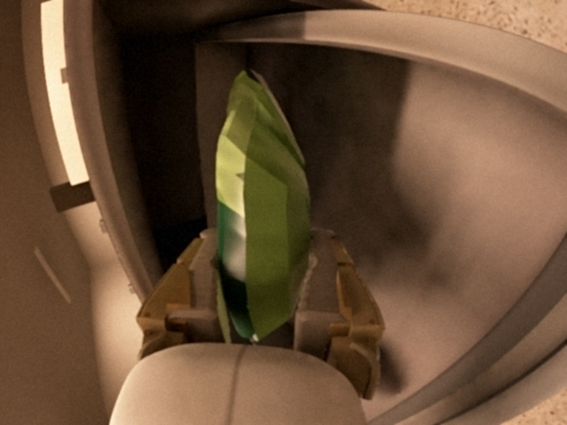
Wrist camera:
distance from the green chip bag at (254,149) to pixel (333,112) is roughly 15.5 centimetres
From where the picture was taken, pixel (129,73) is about 49.6 centimetres away.
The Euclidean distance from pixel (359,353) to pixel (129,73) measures 68.8 centimetres.
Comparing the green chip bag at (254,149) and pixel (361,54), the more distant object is pixel (361,54).
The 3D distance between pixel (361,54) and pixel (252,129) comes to 13.9 centimetres.
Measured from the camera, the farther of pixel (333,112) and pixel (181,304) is pixel (333,112).
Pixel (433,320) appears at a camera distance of 20.1 centimetres.
